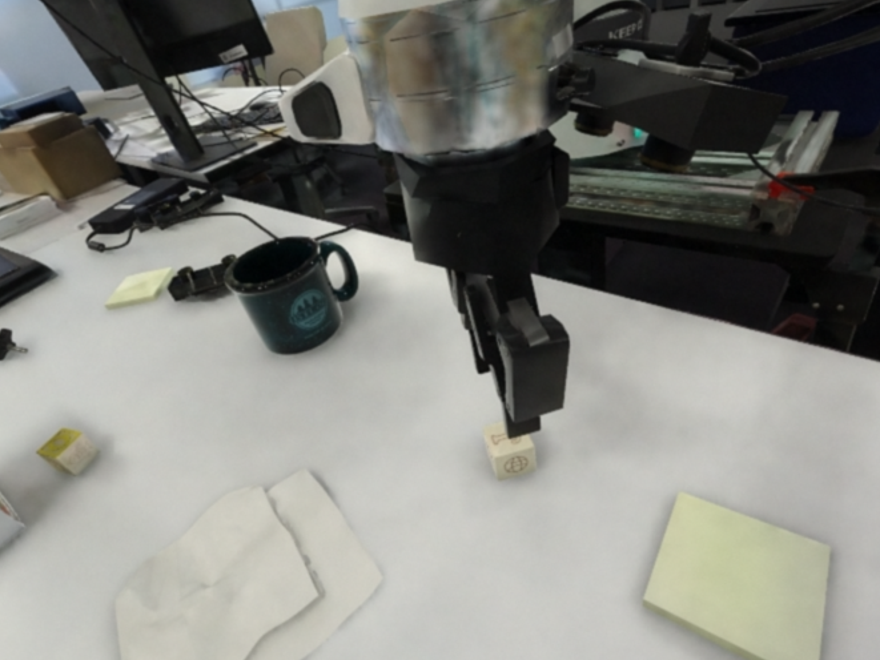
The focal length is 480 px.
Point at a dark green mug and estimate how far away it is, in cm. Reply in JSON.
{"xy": [285, 270], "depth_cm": 55.3}
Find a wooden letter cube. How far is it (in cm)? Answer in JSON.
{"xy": [518, 458], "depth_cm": 33.8}
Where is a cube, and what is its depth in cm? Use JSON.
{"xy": [69, 461], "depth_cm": 43.9}
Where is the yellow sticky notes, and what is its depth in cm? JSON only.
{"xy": [763, 602], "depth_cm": 25.3}
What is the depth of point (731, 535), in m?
0.282
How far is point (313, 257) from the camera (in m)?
0.484
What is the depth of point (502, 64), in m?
0.162
